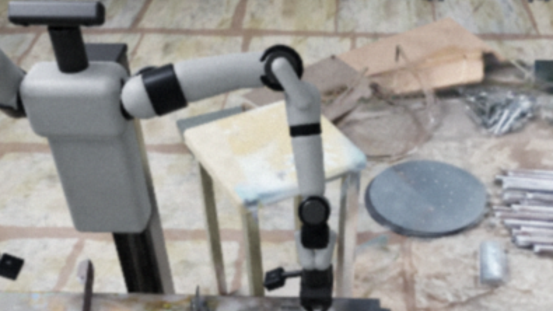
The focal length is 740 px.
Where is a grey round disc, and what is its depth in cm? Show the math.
Location: (433, 205)
Edge pixels: (369, 196), (485, 196)
Apparent span = 485 - 369 = 116 px
Real span ≈ 50.0 cm
Distance = focal length × real span / apparent span = 740 × 50.0 / 116 = 319.0 cm
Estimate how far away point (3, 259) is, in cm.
140.1
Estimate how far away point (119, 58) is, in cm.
159.9
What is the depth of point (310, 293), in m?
1.514
